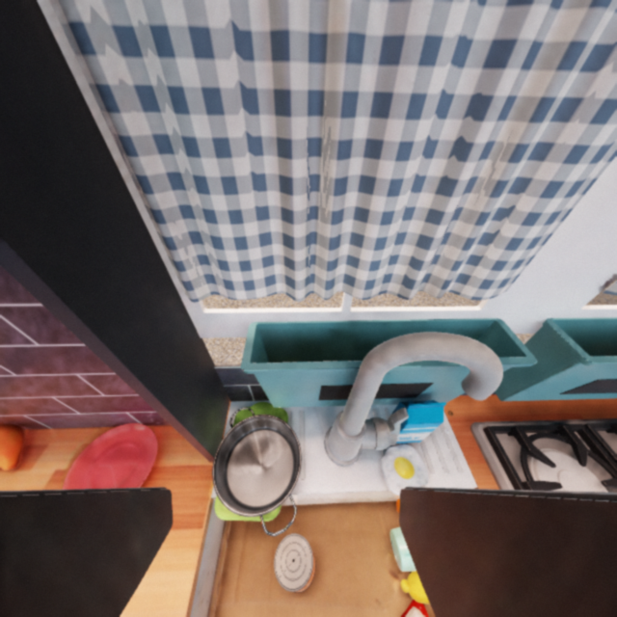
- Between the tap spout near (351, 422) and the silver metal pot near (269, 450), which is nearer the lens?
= tap spout
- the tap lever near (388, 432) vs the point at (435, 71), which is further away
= tap lever near (388, 432)
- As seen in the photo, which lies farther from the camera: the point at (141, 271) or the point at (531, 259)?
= point at (531, 259)
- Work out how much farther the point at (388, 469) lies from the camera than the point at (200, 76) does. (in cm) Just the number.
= 18.7
